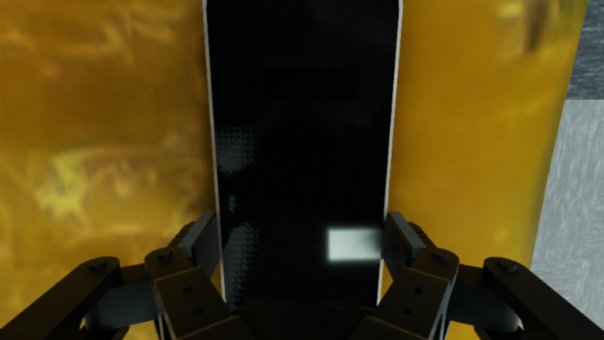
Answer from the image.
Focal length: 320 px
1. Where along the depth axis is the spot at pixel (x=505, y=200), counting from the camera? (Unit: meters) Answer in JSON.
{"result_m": 0.160}
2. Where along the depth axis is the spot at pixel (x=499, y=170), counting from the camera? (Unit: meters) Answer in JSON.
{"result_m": 0.156}
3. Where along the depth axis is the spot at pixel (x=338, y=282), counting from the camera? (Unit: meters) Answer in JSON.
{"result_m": 0.147}
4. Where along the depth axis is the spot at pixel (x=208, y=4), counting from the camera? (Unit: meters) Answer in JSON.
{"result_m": 0.117}
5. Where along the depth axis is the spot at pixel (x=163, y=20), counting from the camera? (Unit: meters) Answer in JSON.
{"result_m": 0.138}
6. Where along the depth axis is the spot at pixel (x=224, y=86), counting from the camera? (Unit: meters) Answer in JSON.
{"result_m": 0.124}
